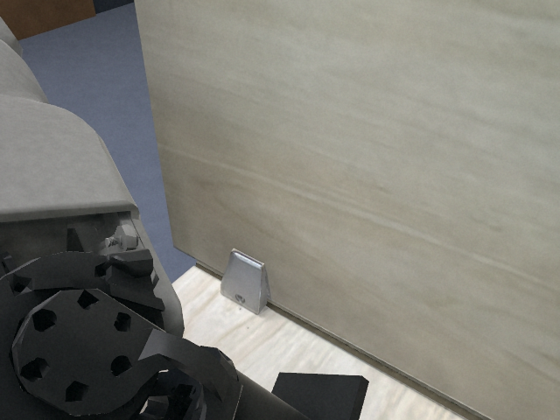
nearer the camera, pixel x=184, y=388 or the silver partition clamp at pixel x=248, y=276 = pixel x=184, y=388
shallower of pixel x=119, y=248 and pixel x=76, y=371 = pixel x=76, y=371
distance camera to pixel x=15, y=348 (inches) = 4.8
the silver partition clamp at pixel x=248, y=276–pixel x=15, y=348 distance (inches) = 10.9
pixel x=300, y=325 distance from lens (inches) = 15.9
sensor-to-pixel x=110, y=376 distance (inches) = 5.1
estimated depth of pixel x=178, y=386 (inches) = 7.4
